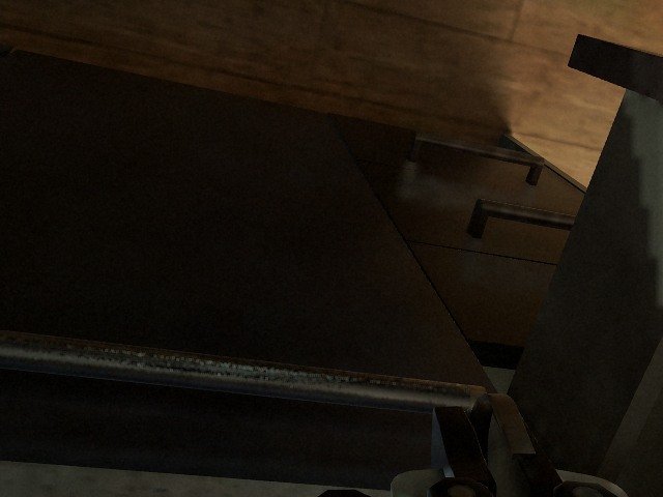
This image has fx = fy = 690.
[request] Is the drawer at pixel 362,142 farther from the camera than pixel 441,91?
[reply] No.
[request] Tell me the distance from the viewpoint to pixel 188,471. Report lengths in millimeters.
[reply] 262 millimeters.
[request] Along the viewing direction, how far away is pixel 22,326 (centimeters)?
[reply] 32.4 centimeters.
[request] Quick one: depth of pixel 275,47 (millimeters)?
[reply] 1034 millimeters.
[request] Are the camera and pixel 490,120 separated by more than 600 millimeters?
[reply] Yes.
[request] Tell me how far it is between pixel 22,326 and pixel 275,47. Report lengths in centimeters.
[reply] 79.0 centimeters.
